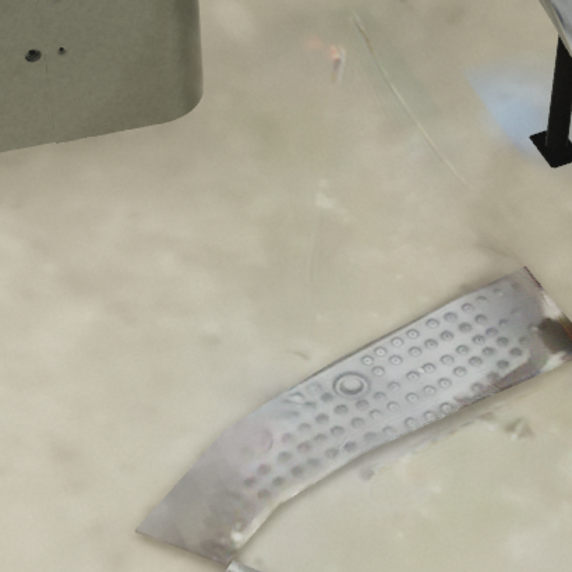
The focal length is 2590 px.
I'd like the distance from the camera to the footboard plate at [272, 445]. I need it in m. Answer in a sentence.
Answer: I'd say 2.22 m.
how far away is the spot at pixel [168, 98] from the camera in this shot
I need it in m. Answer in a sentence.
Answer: The spot at pixel [168, 98] sits about 2.40 m away.
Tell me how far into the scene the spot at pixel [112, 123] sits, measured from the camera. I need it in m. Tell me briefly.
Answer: Maybe 2.40 m.
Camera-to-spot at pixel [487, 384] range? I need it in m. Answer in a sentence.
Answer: I'd estimate 2.27 m.
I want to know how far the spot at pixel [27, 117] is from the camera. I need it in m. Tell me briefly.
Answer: Depth: 2.37 m.
